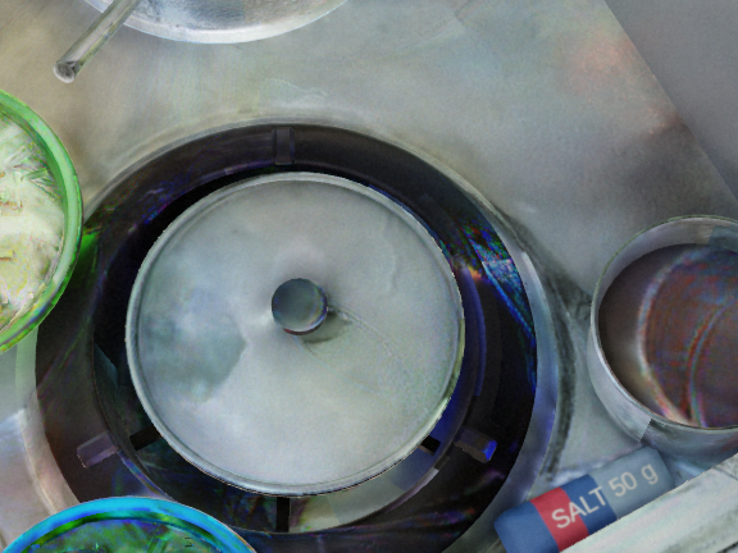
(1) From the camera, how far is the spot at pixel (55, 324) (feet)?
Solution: 5 feet
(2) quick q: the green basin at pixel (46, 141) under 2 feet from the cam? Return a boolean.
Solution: false
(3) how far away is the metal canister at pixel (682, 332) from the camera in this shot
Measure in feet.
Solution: 5 feet
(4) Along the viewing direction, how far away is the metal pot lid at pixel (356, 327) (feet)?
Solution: 5 feet
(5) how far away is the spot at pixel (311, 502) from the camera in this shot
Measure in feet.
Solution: 6 feet
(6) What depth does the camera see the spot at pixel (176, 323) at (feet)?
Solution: 5 feet
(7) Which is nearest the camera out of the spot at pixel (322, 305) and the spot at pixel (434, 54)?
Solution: the spot at pixel (322, 305)
